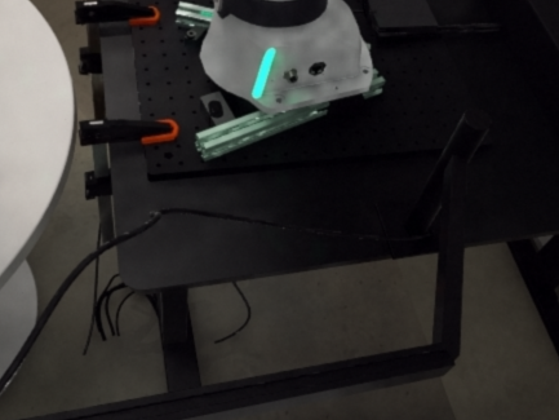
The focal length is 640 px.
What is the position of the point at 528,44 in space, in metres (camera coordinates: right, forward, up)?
(0.377, 0.927, 0.250)

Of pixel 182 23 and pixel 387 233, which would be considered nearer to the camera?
pixel 387 233

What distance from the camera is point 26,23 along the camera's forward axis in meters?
1.058

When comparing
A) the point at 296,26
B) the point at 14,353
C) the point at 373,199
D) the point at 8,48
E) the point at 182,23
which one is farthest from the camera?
the point at 14,353

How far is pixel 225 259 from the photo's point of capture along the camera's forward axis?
0.719m

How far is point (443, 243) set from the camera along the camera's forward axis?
0.588 meters

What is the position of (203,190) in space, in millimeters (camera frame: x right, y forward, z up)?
(-88, 762, 24)

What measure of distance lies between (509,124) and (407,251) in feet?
0.937

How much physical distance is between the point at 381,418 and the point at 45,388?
74.8cm

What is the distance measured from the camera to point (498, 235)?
0.784 m

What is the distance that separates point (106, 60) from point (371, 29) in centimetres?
38.2

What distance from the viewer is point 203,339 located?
5.138 ft

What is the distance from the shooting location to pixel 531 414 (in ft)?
5.136

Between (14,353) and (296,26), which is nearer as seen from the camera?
(296,26)

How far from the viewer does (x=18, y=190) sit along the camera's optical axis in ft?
2.944

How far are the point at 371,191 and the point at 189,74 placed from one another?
28.3 cm

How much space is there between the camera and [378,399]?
5.053ft

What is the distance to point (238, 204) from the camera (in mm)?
758

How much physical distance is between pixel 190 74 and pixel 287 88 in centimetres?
14.0

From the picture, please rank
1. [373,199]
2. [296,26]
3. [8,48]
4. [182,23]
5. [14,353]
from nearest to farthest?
[296,26], [373,199], [182,23], [8,48], [14,353]

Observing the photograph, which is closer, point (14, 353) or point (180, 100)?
point (180, 100)

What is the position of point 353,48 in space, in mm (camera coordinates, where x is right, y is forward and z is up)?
(90, 773, 199)

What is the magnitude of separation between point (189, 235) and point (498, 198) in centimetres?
39.7
